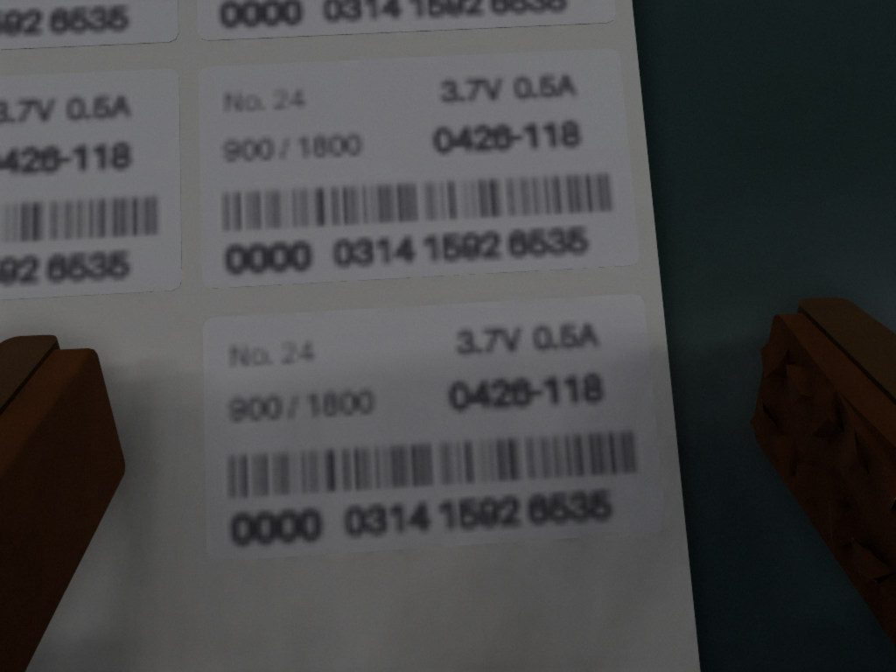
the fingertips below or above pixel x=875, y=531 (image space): Above.
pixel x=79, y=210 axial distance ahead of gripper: 2.3 centimetres.
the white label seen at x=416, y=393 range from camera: 8.2 centimetres.
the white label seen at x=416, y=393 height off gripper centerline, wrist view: Down: 0.7 centimetres.
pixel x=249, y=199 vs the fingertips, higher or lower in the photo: Higher.
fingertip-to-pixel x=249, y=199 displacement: Left: 1.8 centimetres, up: 1.0 centimetres, forward: 2.4 centimetres.
